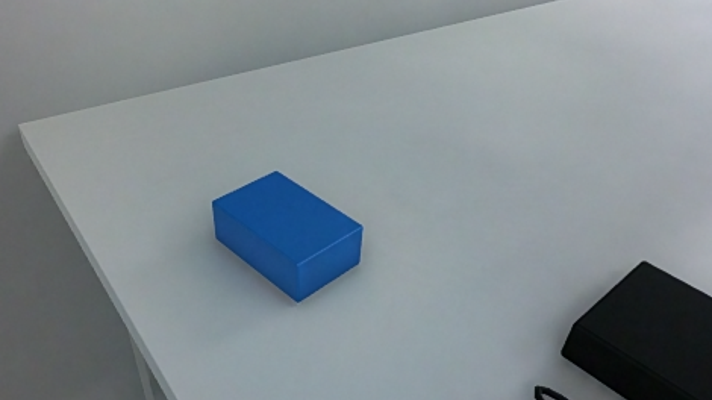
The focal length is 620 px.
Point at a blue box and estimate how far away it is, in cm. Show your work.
Location: (261, 220)
Edge pixels: (235, 189), (342, 274)
Span in pixels = sqrt((342 - 235)^2 + (274 - 189)^2) = 137 px
Real span ≈ 9.7 cm
Distance from the camera = focal length * real span / span in pixels = 620 * 9.7 / 137 = 43.9 cm
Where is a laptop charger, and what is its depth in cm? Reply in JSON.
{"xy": [674, 331], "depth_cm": 36.1}
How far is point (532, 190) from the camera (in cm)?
51.7
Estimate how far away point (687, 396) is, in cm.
32.7
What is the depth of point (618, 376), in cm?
35.4
